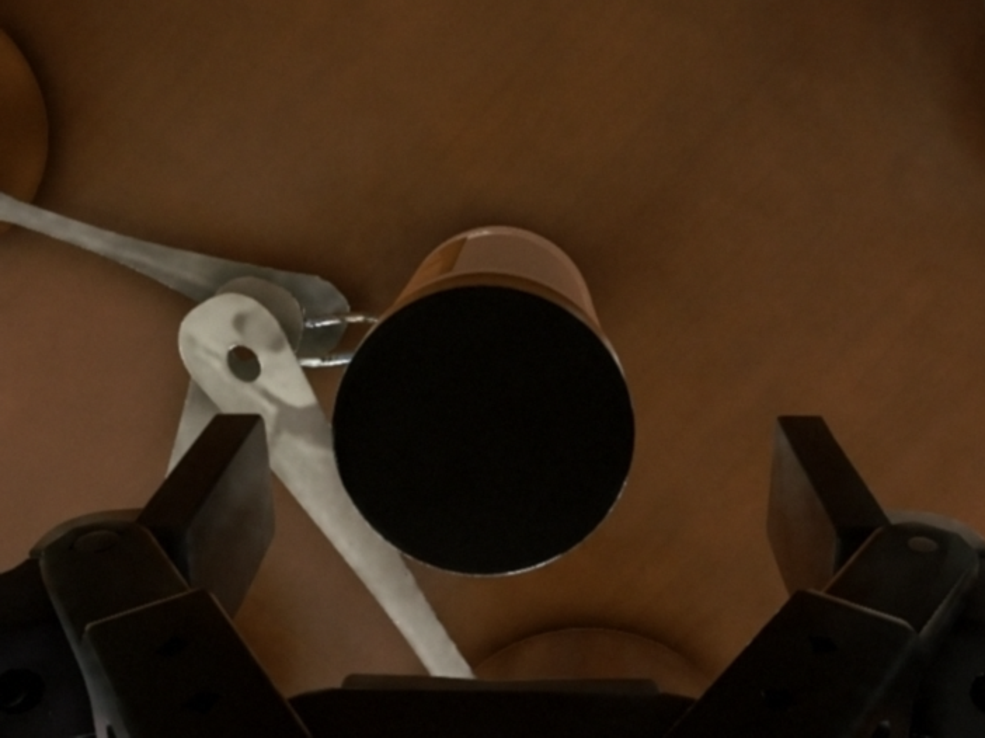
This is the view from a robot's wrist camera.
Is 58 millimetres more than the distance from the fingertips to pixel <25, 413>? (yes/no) No
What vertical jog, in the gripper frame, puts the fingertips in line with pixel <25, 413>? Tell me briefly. It's 22 millimetres down.
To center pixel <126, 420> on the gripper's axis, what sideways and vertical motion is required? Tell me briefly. Shift 94 millimetres left and 24 millimetres down.
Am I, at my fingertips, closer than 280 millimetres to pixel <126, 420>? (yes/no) Yes
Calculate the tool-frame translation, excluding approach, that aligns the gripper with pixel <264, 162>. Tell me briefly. Move 58 millimetres left and 35 millimetres up.
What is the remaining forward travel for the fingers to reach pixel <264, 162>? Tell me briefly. Around 75 millimetres forward.
